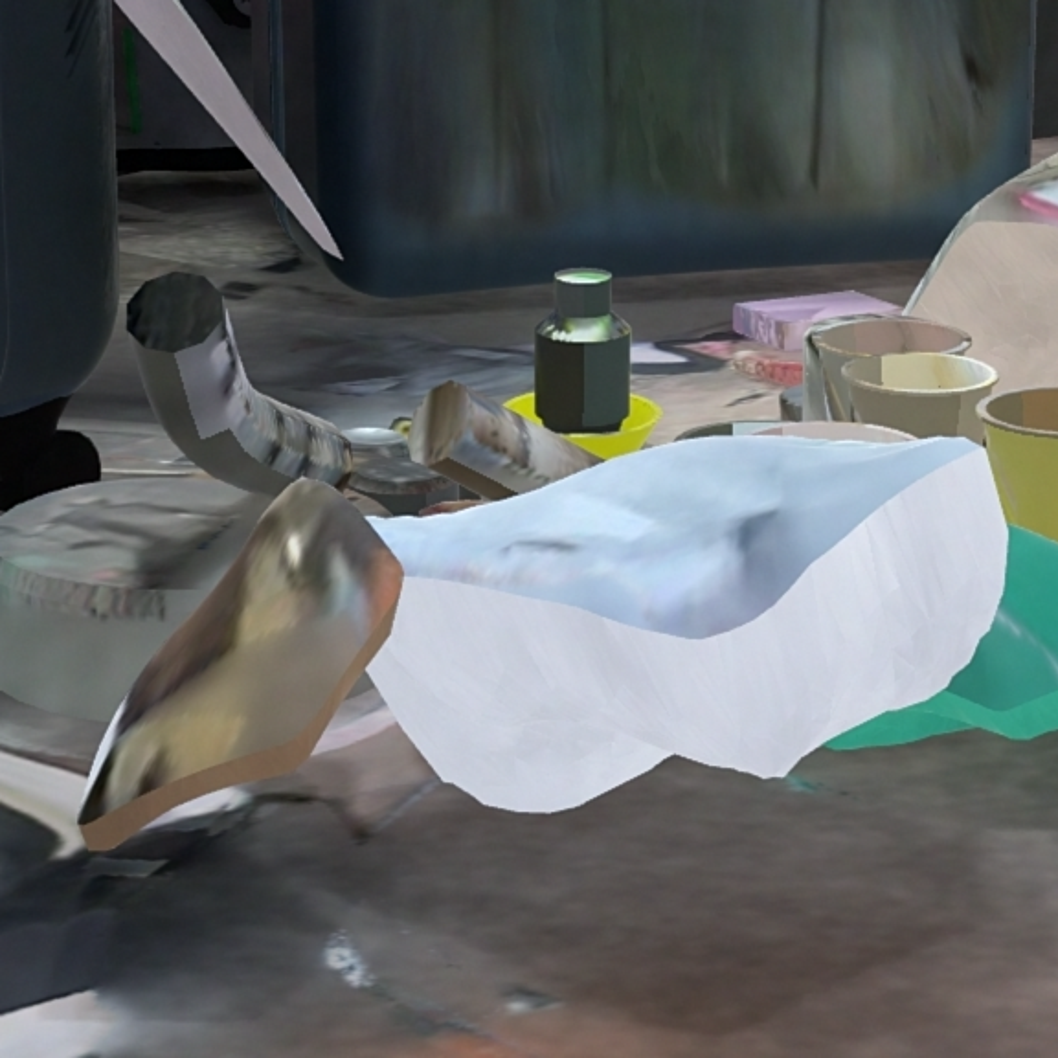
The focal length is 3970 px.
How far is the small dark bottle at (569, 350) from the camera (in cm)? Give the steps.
Physical size ≈ 5.2 cm
Edges: (534, 350), (630, 350)
Size in pixels = 630 - 534 = 96 px
Distance from the camera = focal length · physical size / size in pixels = 3970 · 5.2 / 96 = 215.0 cm
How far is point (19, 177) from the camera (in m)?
1.93
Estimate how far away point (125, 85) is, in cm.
281.1
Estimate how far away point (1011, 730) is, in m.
1.65
